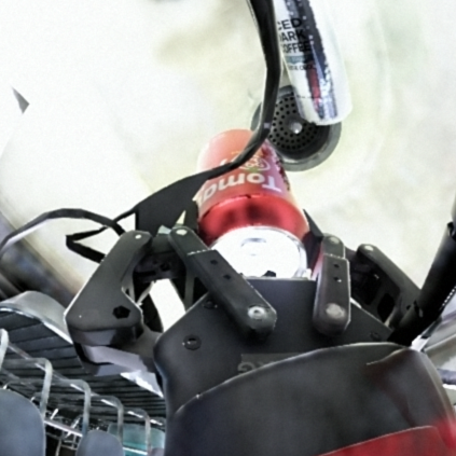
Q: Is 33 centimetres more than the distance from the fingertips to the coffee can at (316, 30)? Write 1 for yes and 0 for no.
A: 1
